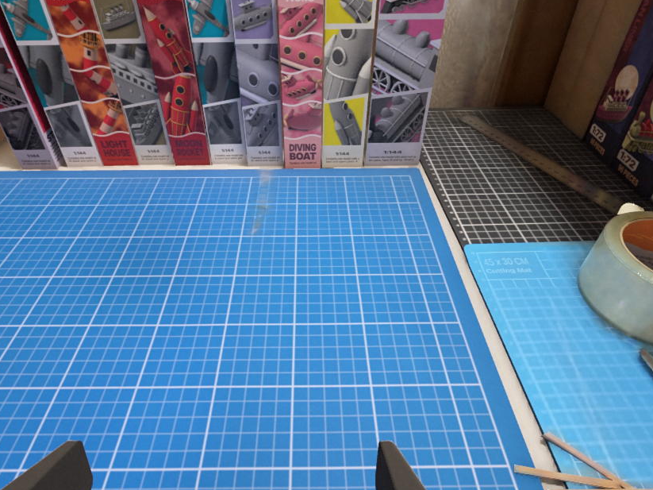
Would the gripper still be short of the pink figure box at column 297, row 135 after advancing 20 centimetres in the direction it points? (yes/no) yes
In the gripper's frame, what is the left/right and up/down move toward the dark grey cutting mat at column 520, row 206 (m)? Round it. right 0.23 metres, then down 0.06 metres
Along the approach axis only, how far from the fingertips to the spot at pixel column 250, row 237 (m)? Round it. roughly 0.29 metres
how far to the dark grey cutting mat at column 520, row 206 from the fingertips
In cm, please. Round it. roughly 40 centimetres
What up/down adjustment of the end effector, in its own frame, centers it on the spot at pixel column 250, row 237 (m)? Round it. down 0.08 metres
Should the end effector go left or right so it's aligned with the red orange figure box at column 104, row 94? left
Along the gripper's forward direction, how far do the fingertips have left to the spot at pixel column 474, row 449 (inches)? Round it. roughly 4 inches
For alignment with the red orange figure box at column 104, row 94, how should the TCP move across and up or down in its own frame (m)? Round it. left 0.19 metres, then up 0.04 metres
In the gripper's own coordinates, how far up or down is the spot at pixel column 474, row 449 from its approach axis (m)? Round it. down 0.12 metres
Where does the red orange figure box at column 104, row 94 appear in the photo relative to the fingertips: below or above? above
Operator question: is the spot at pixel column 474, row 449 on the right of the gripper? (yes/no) yes
